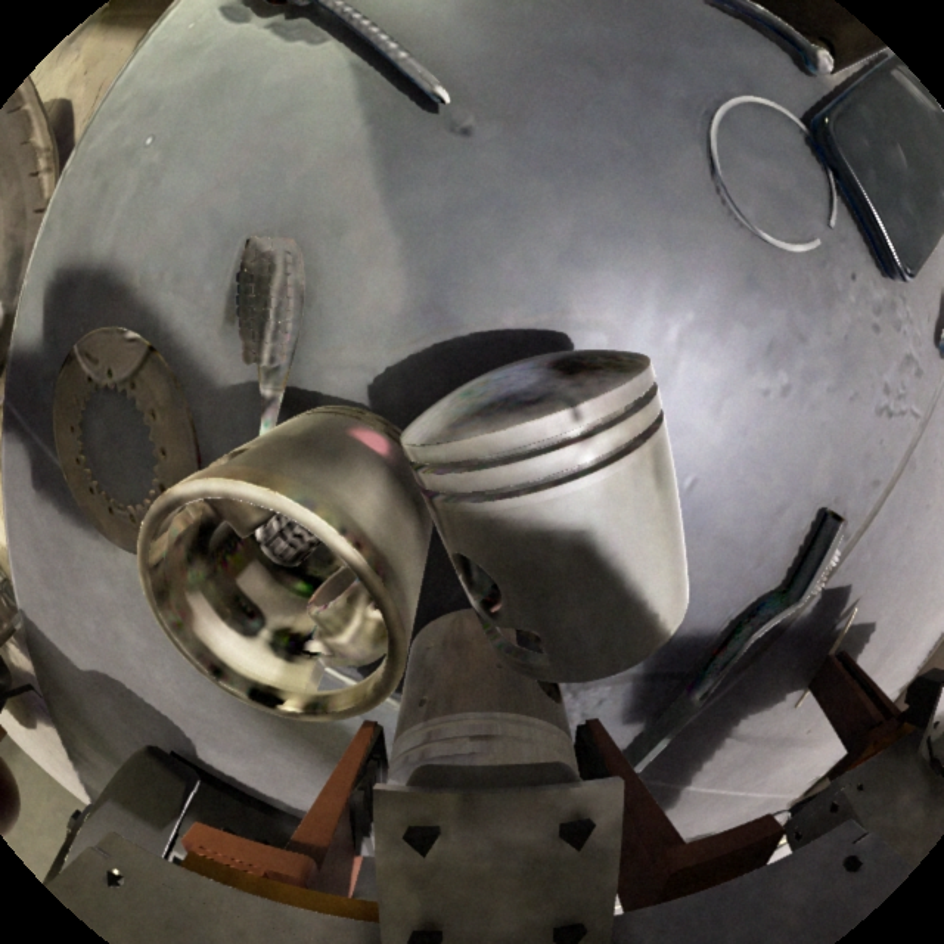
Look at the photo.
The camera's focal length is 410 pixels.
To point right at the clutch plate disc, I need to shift 113 mm to the left and 115 mm up.
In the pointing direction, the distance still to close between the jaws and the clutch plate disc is 6 mm.
